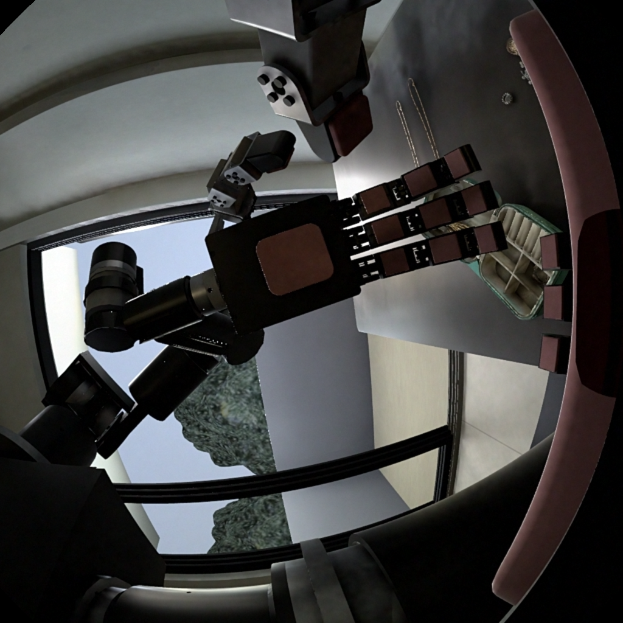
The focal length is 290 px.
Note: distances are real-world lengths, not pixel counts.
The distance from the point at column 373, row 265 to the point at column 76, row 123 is 31 in.
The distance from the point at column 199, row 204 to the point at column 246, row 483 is 50 in.
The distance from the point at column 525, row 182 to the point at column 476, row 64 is 7 in.
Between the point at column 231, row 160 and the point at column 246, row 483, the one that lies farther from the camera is the point at column 246, row 483.
